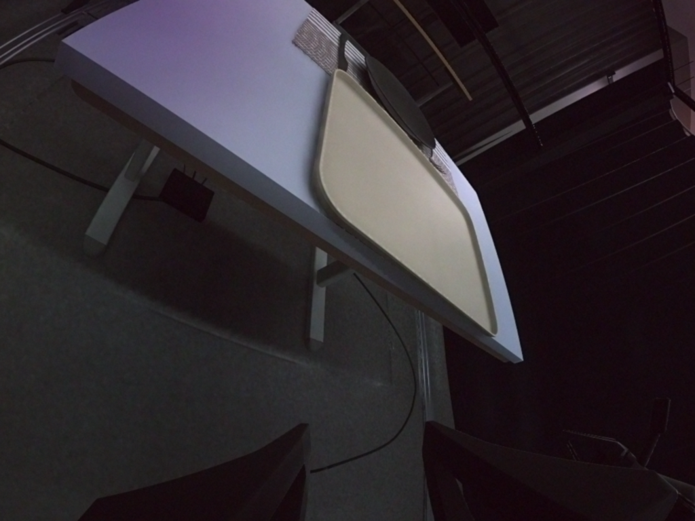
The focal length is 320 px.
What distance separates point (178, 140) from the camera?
0.574 feet

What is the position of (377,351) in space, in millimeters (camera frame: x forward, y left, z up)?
(1266, -120, -370)

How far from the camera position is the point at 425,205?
424mm

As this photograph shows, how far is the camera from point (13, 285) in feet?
1.327

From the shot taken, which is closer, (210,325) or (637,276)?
(210,325)

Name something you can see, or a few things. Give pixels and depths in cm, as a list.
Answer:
- striped placemat (320, 33): 42.9 cm
- beige tray (411, 201): 38.9 cm
- black round plate (389, 83): 56.0 cm

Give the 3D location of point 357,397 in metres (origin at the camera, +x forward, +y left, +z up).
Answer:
(1.072, -0.035, -0.488)

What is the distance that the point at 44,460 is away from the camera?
327 millimetres

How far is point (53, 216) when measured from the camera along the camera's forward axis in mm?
519

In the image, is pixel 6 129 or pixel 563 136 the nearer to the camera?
pixel 6 129

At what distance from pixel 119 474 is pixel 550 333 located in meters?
1.756

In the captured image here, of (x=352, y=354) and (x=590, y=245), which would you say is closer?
(x=352, y=354)

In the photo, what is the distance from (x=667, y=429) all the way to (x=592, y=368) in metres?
0.530

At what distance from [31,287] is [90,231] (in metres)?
0.193

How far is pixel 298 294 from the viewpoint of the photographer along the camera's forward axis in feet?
3.480

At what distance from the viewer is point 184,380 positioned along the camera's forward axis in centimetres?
65.3

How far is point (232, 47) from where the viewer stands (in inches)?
9.09

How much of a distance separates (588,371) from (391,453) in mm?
984
